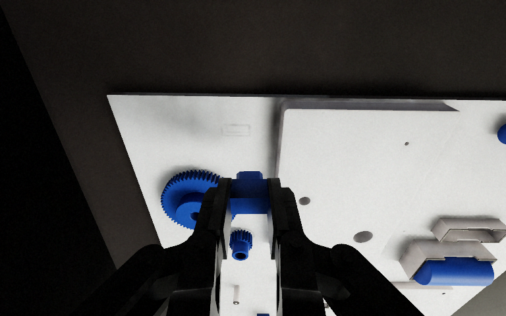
lateral correction for the large blue cylinder seen at x=434, y=272 ... right
